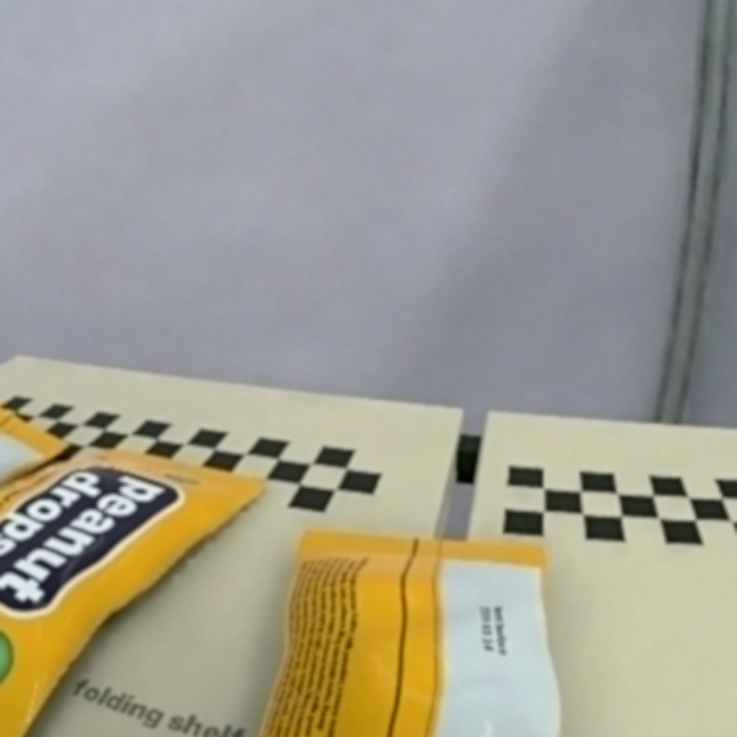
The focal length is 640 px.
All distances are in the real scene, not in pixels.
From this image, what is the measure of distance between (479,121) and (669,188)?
198 mm

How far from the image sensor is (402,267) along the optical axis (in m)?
0.49

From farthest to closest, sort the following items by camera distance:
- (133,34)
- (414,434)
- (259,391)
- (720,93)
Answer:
1. (720,93)
2. (133,34)
3. (259,391)
4. (414,434)

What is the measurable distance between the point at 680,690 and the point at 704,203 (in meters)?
0.51

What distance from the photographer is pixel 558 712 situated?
0.10m

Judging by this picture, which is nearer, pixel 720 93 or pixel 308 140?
pixel 308 140

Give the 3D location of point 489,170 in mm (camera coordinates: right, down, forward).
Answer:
(92, -154, 477)

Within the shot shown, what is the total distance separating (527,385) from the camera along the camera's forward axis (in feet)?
1.84

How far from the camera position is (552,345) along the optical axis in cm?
55.3

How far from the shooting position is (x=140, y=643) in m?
0.14

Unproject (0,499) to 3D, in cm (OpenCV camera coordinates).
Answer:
(-10.6, 3.8, 16.3)

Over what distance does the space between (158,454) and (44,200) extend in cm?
28.3

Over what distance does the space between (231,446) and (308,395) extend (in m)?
0.05

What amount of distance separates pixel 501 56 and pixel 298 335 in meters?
0.27

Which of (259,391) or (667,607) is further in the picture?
(259,391)

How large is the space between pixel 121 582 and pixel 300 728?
66 mm

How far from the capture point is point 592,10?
0.44m

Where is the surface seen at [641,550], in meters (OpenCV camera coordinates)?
(0.078, 0.054, 0.170)

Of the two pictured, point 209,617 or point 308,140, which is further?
point 308,140

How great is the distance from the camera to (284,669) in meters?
0.12

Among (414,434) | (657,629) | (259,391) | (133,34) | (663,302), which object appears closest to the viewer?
(657,629)

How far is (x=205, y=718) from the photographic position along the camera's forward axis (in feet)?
0.40

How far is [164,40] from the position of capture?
386mm
